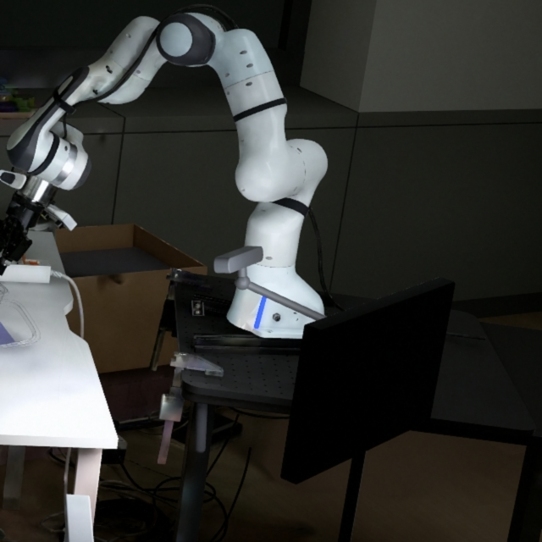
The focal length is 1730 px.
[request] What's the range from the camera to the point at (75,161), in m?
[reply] 3.65 m
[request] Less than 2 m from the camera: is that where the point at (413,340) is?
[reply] no
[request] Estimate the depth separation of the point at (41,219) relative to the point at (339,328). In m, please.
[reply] 2.16 m
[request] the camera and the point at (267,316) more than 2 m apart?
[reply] yes
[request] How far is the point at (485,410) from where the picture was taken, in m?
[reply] 3.50 m
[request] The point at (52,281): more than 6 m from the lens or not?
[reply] no
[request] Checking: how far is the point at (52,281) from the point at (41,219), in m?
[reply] 0.99 m
